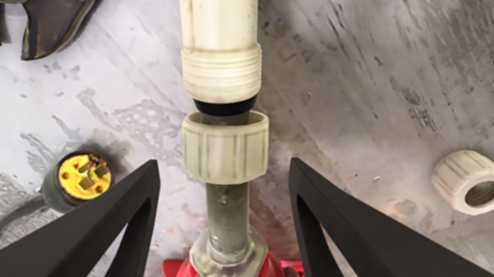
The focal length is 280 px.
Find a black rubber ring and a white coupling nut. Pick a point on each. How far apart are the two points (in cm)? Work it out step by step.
Black rubber ring: pixel (222, 109), depth: about 10.4 cm
White coupling nut: pixel (221, 163), depth: about 11.1 cm
Gap in the image plane: about 2.1 cm
Depth gap = 11.1 - 10.4 = 0.7 cm
Straight-line distance = sqrt(gap in the image plane^2 + depth gap^2) = sqrt(2.1^2 + 0.7^2) = 2.2 cm
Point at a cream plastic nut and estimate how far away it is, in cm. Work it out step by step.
Location: (456, 183)
Edges: (448, 203), (491, 161)
Span in the image = sqrt((491 - 448)^2 + (203 - 161)^2) = 60 px
True span: about 3.9 cm
Distance = focal length * true span / span in the image = 280 * 3.9 / 60 = 18.2 cm
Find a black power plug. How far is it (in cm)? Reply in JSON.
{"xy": [72, 185], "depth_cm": 17.3}
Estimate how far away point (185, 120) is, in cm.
11.9
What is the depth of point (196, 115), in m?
0.134
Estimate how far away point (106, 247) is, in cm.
6.9
